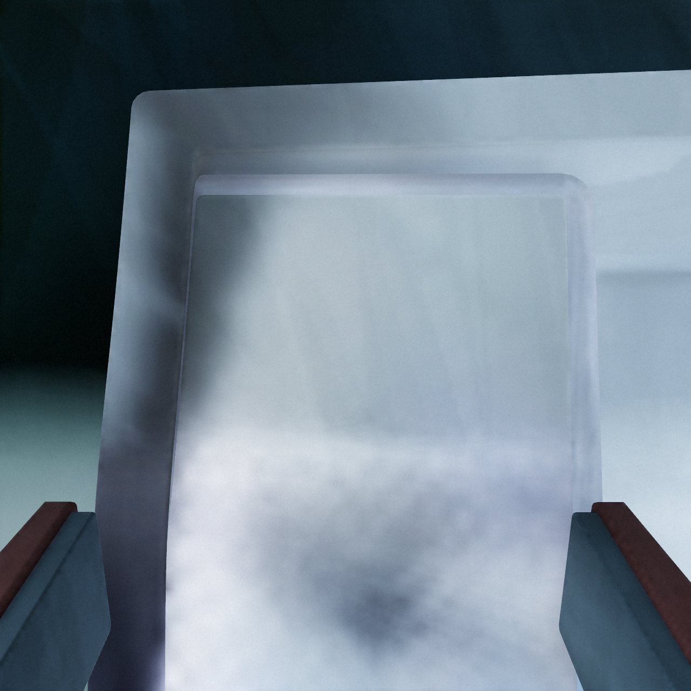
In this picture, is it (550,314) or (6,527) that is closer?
(550,314)

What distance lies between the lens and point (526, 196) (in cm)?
13.8

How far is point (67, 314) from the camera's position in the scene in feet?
0.847

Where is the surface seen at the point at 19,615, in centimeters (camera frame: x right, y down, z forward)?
(-3.4, 2.8, 7.4)

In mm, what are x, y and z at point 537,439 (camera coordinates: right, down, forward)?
(35, 17, 129)

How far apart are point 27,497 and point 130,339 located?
0.455 feet

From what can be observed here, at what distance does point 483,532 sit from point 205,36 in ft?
0.751

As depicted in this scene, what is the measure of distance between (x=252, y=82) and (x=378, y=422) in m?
0.184

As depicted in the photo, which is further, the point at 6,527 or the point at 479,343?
the point at 6,527

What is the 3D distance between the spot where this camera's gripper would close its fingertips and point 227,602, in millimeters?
37

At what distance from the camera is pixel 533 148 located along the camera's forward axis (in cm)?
14.2

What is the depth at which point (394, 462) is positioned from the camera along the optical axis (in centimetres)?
13.0

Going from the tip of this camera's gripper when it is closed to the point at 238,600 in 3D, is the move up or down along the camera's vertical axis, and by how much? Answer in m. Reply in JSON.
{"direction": "down", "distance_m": 0.018}

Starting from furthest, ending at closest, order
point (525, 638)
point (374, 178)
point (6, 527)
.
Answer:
point (6, 527) → point (374, 178) → point (525, 638)

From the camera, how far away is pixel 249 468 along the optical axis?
13.3 centimetres

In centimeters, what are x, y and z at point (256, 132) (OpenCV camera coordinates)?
(-1.8, -4.4, 14.5)

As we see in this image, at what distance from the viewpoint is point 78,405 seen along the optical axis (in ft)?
0.824

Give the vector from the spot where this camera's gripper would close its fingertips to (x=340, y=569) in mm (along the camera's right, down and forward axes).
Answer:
(1, 12, 25)

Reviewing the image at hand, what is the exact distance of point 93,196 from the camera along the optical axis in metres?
0.266

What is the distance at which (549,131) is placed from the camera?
0.139m

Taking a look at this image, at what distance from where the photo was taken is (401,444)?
0.131m

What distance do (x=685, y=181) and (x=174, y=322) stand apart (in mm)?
115

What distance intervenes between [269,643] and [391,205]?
3.38 inches

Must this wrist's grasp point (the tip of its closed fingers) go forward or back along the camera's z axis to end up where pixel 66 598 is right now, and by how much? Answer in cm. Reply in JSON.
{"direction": "back", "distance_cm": 1.9}

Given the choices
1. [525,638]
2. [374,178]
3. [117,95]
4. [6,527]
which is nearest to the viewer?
[525,638]

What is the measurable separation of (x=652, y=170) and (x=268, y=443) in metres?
0.100
